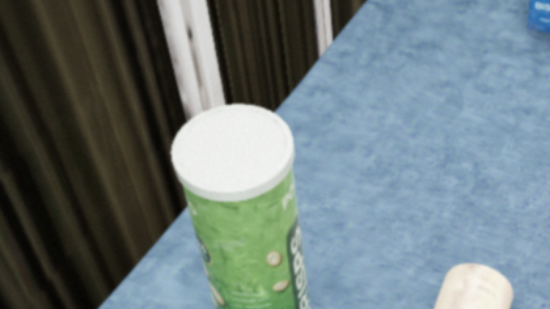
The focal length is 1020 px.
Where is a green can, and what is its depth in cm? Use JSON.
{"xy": [269, 244], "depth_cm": 61.9}
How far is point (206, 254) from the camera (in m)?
0.64
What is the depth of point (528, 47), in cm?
98.8
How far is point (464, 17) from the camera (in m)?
1.02
